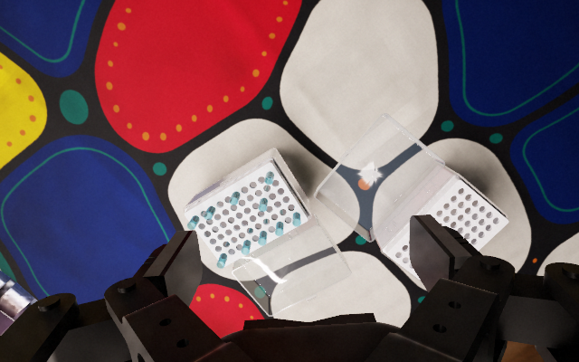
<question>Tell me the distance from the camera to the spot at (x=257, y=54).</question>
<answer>roughly 39.5 cm</answer>
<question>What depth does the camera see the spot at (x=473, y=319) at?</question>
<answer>roughly 7.1 cm</answer>
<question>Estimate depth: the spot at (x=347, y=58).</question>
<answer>roughly 39.5 cm</answer>
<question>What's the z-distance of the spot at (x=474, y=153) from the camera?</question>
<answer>roughly 42.5 cm</answer>
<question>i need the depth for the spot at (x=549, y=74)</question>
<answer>roughly 39.8 cm</answer>
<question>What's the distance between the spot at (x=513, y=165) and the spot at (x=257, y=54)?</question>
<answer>roughly 32.6 cm</answer>
